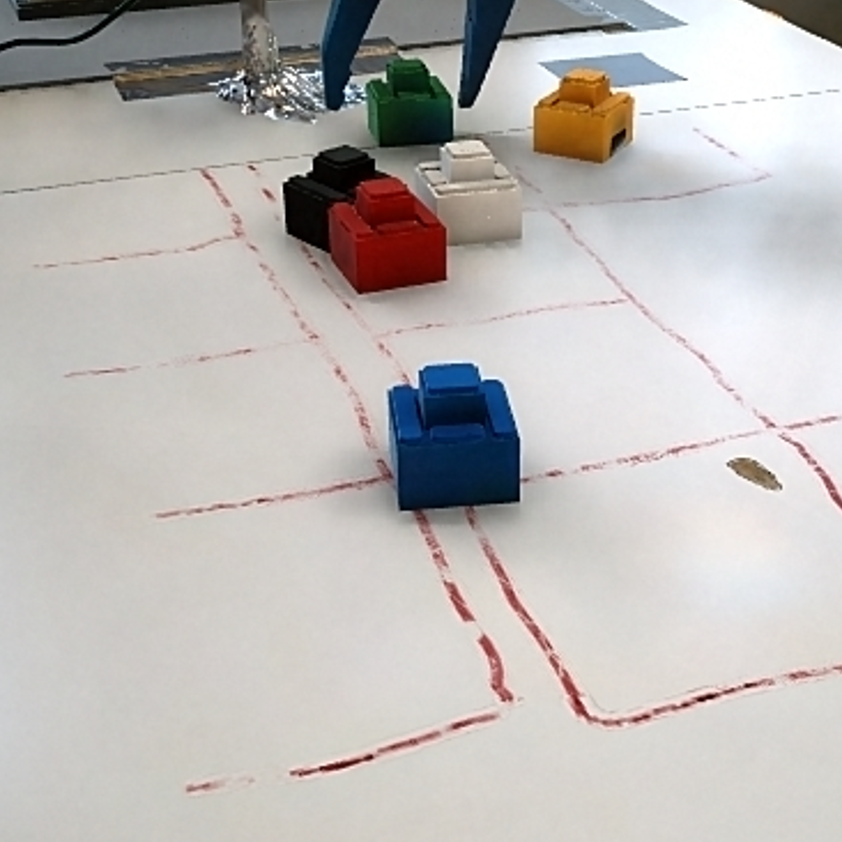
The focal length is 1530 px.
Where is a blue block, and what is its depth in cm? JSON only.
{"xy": [445, 417], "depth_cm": 39.6}
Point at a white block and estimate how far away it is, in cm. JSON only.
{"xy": [484, 189], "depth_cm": 54.4}
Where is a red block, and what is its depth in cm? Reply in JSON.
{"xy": [378, 219], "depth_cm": 51.2}
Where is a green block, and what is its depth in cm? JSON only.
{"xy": [410, 116], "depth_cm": 63.6}
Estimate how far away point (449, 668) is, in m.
0.344
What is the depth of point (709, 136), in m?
0.659
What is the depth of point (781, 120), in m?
0.680
